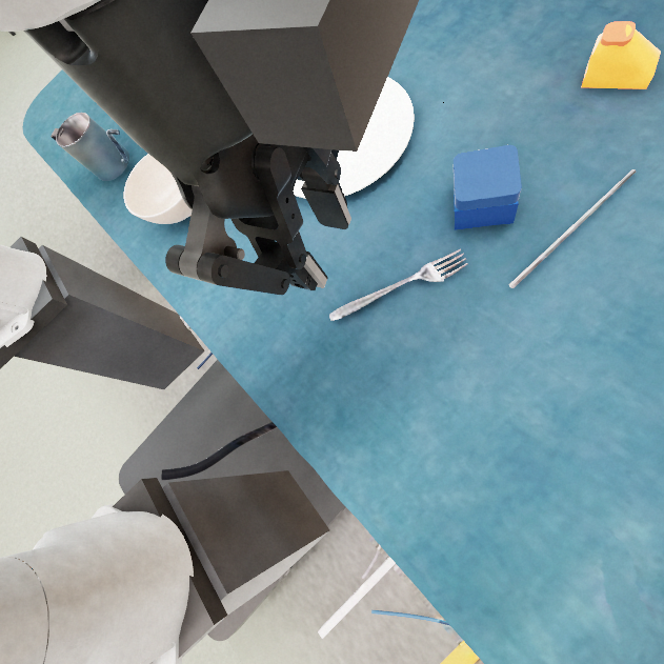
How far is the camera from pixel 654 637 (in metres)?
0.29

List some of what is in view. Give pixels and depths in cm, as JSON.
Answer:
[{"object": "silver fork", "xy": [425, 272], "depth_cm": 42.3}, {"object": "silver metal pitcher", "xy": [99, 157], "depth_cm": 60.6}, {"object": "thin silver stick", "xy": [604, 199], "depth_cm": 39.0}, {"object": "blue box", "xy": [491, 180], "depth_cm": 38.2}, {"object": "yellow toy block", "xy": [634, 69], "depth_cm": 40.4}]

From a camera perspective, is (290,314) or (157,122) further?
(290,314)

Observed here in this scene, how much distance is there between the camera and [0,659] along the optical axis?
233 millimetres

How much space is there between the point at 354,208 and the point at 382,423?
10.64 inches

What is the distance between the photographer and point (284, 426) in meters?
0.42

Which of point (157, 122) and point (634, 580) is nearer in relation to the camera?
point (157, 122)

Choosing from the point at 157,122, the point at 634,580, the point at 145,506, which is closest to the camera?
the point at 157,122

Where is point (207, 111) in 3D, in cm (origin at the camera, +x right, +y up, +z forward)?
(-3.6, 6.3, 10.8)

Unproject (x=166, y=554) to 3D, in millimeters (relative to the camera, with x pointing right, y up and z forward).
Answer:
(-166, -223, 374)

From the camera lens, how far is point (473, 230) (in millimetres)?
427

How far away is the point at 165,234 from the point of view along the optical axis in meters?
0.57

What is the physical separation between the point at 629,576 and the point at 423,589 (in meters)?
0.16

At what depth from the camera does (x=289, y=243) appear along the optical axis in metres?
0.19

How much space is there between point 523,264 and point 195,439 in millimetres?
985

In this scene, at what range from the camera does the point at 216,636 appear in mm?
906

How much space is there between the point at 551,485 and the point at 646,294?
0.662 ft

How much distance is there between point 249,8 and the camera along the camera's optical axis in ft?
0.20
